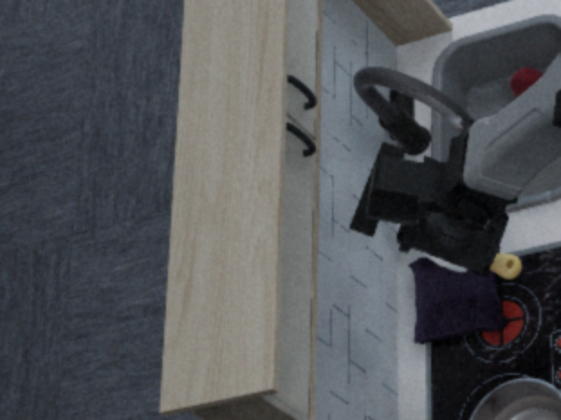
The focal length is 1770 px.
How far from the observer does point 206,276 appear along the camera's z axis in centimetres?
155.9

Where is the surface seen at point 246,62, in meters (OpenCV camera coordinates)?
(-0.031, -0.136, 1.644)

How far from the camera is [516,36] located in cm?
205.4

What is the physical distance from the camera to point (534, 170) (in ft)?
5.099

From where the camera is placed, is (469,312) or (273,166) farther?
(469,312)

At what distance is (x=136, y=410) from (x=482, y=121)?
1.492 m

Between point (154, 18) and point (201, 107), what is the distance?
67.28 inches

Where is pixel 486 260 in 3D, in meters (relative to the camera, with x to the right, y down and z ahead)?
(0.208, 0.051, 1.783)

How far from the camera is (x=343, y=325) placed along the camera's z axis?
1.849 metres

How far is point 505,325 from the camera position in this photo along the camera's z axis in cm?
188.4

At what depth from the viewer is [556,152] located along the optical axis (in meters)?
1.515

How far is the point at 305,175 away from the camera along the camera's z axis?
1.711m

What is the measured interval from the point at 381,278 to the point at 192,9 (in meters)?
0.411

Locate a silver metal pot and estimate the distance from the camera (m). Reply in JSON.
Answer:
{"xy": [525, 411], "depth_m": 1.823}

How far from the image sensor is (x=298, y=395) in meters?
1.601

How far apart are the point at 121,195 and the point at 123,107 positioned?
0.186 m
